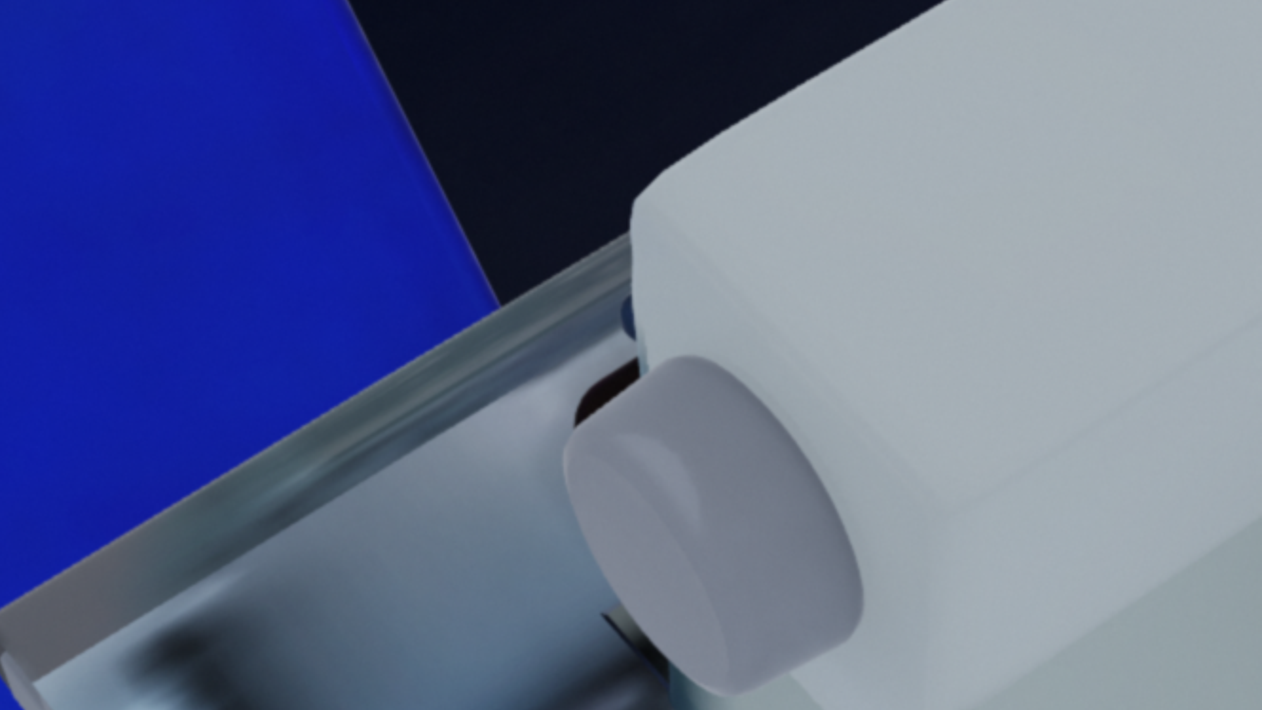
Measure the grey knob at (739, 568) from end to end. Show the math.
True size ≈ 7.4 cm
Edges: (622, 392), (803, 664)
Size in the image = √((803 − 622)² + (664 − 392)²) = 327 px
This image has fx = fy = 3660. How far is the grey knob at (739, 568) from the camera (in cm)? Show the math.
Distance = focal length × true size ÷ size in the image = 3660 × 7.4 ÷ 327 = 82.8 cm
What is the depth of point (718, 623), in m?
0.812
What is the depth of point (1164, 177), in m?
0.807
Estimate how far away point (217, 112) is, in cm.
145.5
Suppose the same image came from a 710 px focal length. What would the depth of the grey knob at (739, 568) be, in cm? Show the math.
Distance = focal length × true size ÷ size in the image = 710 × 7.4 ÷ 327 = 16.1 cm
